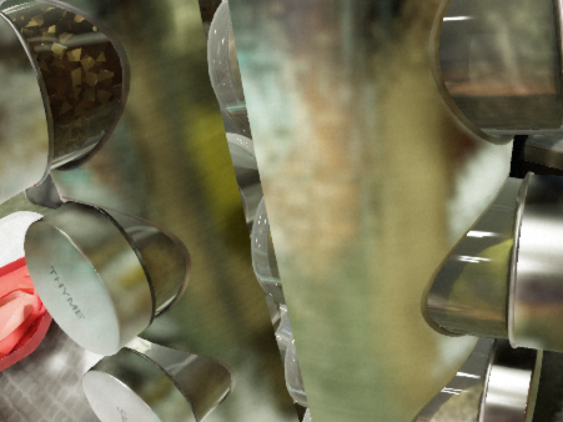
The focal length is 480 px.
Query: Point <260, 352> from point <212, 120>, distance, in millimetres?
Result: 88
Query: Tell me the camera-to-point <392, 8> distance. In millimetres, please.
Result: 67
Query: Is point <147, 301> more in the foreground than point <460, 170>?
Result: no
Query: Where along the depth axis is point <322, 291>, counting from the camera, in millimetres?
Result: 104
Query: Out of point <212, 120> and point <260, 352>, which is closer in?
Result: point <212, 120>
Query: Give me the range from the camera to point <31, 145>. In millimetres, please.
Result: 88
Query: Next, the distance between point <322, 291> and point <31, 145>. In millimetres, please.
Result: 70
